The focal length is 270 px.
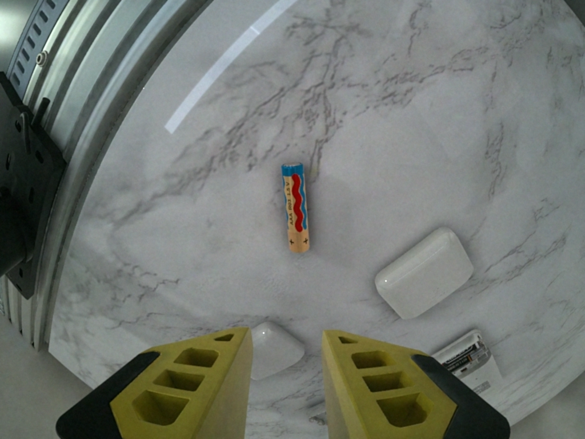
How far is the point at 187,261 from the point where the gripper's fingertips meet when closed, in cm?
8.6

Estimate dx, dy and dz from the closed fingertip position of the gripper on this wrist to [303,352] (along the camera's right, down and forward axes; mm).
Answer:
(9, 47, 72)

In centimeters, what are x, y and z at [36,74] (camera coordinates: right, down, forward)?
(-18.2, -10.3, 10.6)

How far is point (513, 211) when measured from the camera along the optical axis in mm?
125

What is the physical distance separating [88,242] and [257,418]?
238 millimetres

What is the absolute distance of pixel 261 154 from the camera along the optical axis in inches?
4.88

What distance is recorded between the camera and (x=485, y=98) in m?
0.102

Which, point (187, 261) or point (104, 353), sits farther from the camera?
point (104, 353)

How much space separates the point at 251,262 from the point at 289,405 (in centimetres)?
16.8

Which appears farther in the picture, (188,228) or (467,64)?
(188,228)

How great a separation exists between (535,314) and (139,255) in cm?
32.2

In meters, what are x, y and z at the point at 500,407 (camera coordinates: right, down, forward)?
(0.298, 0.268, 0.231)

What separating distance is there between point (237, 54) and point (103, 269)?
172 millimetres

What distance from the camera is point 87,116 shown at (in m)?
0.128

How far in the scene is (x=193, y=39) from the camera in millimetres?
102

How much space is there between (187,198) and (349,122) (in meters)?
0.091

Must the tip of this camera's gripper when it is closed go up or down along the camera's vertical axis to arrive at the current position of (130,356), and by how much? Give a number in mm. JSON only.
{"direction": "down", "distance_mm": 93}

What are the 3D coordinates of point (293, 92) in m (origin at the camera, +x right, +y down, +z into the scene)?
(0.001, -0.057, 0.112)

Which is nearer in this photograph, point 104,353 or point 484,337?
point 484,337

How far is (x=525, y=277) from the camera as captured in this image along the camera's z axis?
0.468 feet

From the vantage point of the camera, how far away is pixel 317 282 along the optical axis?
151mm

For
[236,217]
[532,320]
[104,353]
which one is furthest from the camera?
[104,353]

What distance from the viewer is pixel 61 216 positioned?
149mm

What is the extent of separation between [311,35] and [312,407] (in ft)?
0.915

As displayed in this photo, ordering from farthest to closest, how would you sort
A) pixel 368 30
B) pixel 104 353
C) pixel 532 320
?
1. pixel 104 353
2. pixel 532 320
3. pixel 368 30

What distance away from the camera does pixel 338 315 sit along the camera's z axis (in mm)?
160

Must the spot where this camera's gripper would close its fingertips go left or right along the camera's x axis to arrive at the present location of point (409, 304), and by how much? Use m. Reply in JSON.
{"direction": "right", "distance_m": 0.069}
